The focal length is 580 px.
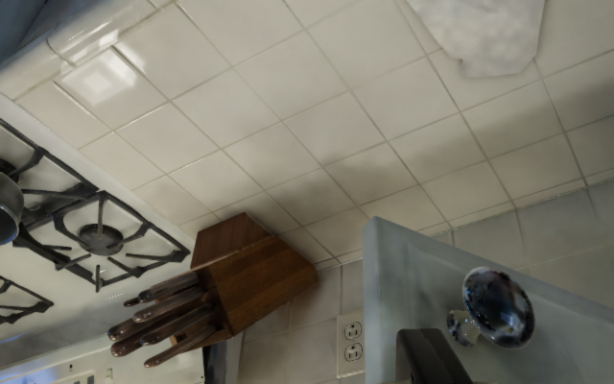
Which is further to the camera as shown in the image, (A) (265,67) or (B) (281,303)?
(B) (281,303)

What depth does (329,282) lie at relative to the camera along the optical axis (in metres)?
1.084

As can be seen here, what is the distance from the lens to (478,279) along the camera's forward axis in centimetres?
20.3

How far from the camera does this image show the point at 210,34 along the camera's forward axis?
2.346 ft

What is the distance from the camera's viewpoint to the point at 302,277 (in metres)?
1.045

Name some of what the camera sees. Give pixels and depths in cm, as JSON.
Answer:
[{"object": "burner grate", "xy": [35, 213], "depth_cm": 99.5}, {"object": "knife", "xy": [157, 294], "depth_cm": 77.0}, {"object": "silver pot", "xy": [10, 208], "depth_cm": 87.9}]

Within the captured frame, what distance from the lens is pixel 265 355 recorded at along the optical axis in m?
1.069

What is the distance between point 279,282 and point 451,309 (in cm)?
77.1

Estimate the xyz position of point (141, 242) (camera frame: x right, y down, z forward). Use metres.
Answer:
(-0.319, 0.097, 1.117)

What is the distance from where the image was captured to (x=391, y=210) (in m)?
0.965

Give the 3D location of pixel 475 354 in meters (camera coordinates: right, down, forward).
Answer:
(0.063, 0.060, 0.215)

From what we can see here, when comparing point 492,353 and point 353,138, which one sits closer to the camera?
point 492,353

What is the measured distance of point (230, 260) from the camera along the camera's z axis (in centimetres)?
88.7

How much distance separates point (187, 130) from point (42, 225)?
1.307 ft

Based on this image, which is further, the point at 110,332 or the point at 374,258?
the point at 110,332

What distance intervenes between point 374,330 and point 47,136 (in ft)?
2.594

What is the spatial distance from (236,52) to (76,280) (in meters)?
0.713

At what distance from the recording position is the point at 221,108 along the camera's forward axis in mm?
807
